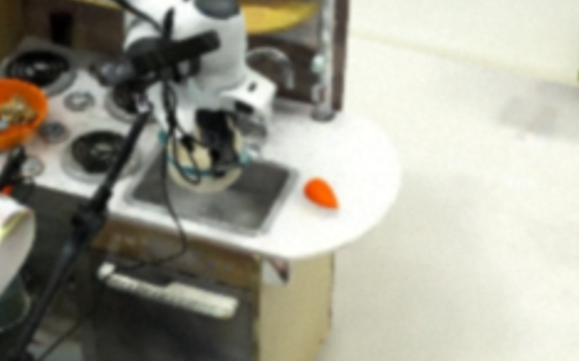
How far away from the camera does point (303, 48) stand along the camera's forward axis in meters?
2.70

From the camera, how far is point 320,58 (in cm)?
263.6

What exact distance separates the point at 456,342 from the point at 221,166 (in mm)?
884

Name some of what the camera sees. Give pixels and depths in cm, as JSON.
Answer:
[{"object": "dark grey door", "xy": [167, 315], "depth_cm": 267.9}, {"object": "orange bowl", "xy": [33, 95], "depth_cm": 269.8}]

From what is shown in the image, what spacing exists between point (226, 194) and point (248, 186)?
1.61 inches

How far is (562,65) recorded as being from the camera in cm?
381.4

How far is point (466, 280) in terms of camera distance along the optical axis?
324.8cm

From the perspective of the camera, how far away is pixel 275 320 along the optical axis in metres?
2.69

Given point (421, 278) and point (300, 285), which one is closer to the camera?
point (300, 285)

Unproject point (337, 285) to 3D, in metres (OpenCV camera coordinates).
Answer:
(0.100, 0.217, 3.233)

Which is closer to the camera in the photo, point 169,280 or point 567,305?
point 169,280

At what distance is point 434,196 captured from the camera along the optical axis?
11.297 ft

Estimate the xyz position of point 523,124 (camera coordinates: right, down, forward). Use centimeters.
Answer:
(54.8, -13.0, 363.7)

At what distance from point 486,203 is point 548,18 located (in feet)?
2.45

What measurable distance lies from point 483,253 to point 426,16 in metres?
0.87

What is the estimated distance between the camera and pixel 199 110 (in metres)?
2.40

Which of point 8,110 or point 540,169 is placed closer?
point 8,110

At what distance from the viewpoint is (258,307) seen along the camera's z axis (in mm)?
2568
